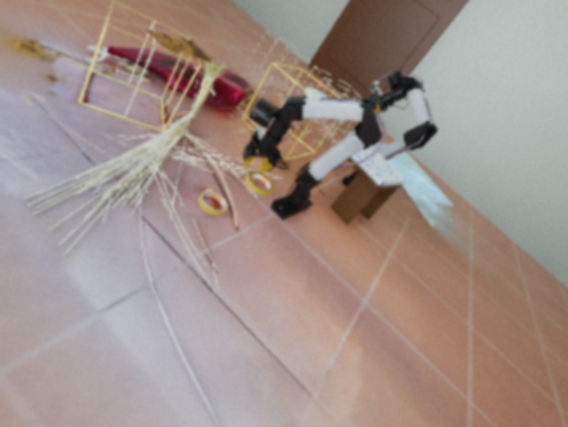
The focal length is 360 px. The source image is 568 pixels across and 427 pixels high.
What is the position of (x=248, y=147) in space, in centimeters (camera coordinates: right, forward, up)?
(-11.6, 118.4, 21.7)

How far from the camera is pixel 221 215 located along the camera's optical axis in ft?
3.448

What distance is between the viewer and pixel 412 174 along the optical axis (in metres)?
2.571

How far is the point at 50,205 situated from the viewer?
764mm

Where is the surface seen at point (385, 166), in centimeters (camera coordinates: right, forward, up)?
(41.5, 145.8, 19.0)

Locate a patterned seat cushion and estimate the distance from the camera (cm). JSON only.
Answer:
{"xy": [372, 169], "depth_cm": 133.3}

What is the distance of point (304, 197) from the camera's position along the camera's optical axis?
48.54 inches

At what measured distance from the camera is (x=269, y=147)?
3.771ft

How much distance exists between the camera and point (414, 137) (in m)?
1.521

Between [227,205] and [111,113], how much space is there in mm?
456

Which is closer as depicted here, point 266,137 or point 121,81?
point 266,137

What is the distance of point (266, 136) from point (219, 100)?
0.578 meters

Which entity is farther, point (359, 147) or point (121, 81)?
point (121, 81)

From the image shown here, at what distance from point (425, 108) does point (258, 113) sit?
834 millimetres

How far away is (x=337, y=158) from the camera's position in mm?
1149

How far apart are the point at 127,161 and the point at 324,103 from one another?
571 millimetres

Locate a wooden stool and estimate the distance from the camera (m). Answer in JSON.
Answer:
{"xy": [354, 197], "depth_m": 1.407}

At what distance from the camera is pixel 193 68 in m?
1.543
